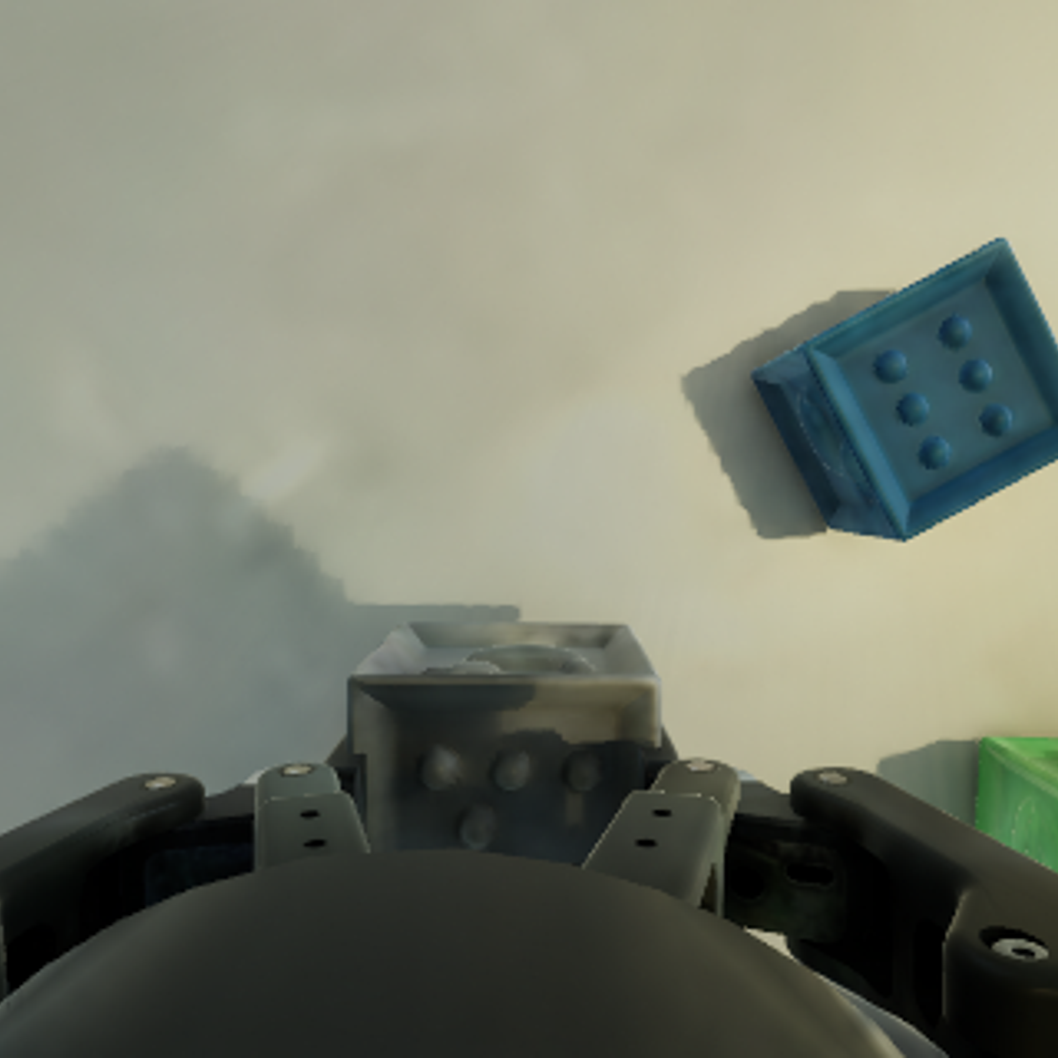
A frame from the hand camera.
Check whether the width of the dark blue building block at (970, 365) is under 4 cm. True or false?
False

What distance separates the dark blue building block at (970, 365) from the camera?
21.0 cm

